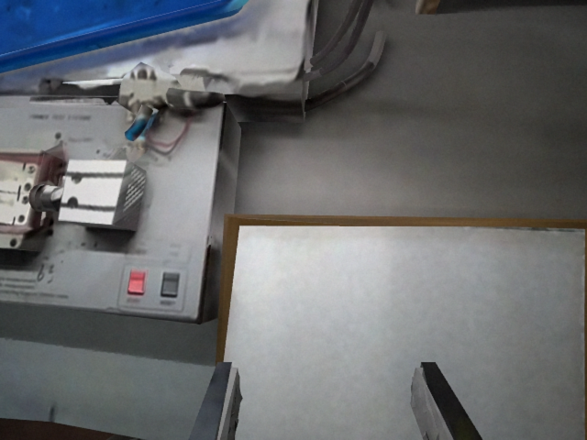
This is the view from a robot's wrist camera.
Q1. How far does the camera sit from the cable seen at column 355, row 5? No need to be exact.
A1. approximately 24 centimeters

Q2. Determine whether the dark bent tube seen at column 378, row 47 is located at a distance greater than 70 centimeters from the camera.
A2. no

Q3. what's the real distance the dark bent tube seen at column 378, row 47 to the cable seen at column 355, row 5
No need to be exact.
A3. approximately 12 centimeters

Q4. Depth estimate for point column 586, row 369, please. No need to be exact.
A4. approximately 25 centimeters

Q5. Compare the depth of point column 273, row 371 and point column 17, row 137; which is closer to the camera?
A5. point column 273, row 371

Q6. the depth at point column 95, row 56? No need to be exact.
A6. approximately 33 centimeters

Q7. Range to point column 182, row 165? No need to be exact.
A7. approximately 30 centimeters

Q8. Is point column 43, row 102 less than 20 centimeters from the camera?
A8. no

